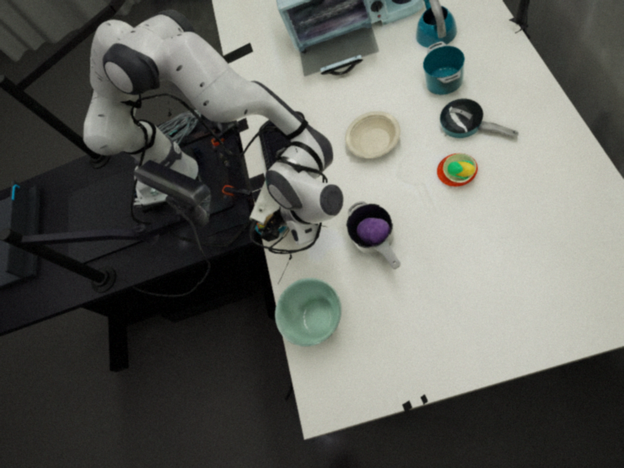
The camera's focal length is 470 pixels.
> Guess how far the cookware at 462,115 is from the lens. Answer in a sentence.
The cookware at 462,115 lies at roughly 128 cm from the camera.
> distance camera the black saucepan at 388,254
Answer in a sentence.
The distance from the camera to the black saucepan at 388,254 comes out to 115 cm.
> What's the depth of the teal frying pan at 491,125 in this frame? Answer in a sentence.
The picture puts the teal frying pan at 491,125 at a depth of 126 cm.
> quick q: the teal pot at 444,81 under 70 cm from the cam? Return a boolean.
false
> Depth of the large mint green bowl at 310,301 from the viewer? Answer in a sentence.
The picture puts the large mint green bowl at 310,301 at a depth of 122 cm.
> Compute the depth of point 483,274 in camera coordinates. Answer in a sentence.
The depth of point 483,274 is 113 cm.
